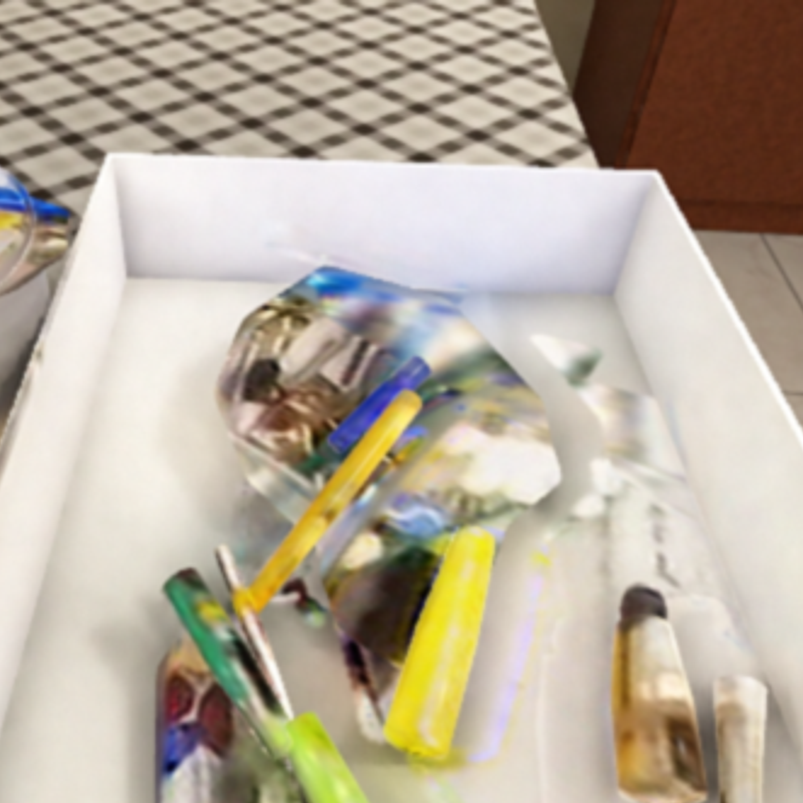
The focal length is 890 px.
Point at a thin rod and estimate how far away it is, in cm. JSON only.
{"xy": [238, 602], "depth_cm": 22.2}
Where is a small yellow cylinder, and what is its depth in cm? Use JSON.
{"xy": [440, 687], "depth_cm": 21.4}
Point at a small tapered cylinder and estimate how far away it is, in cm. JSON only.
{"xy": [670, 770], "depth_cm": 19.3}
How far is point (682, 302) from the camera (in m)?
0.29
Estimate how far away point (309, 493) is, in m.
0.26
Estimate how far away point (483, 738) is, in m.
0.22
